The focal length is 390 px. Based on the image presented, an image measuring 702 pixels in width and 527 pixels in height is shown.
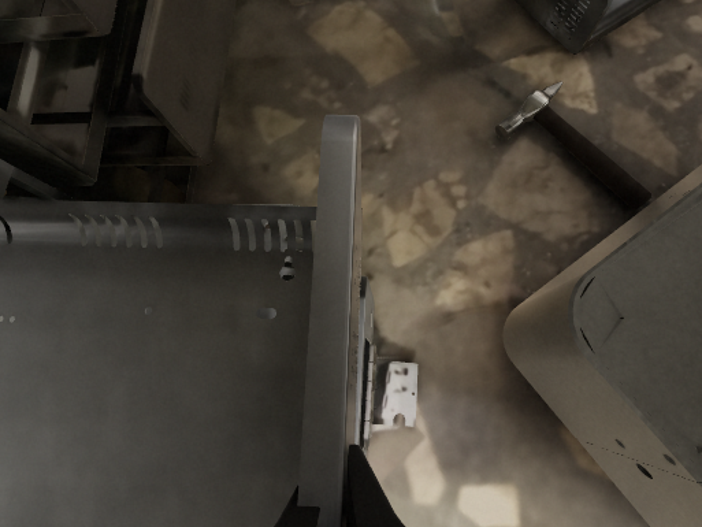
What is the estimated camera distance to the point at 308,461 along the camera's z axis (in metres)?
0.08

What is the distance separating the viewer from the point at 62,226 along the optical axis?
0.20 metres

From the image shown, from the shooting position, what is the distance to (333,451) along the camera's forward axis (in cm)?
7.9

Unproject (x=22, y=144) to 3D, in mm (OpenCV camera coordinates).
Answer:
(-295, -106, 349)

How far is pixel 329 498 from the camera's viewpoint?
0.08 metres

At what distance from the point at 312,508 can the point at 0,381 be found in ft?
0.66

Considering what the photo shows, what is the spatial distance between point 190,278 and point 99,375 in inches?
2.48

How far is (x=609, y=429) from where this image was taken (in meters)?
0.35

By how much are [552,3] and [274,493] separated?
771 mm

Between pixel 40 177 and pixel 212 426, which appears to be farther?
pixel 40 177

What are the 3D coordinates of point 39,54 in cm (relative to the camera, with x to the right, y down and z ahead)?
(-28.3, -18.9, 35.3)

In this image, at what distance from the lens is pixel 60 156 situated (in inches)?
14.72

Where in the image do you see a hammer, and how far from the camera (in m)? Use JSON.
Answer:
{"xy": [627, 182], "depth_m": 0.557}

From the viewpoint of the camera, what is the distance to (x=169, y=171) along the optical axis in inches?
26.14

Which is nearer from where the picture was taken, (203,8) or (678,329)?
(678,329)

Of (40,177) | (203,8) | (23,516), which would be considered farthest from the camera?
(203,8)

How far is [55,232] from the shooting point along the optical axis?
0.674 feet

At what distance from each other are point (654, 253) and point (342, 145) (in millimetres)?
326
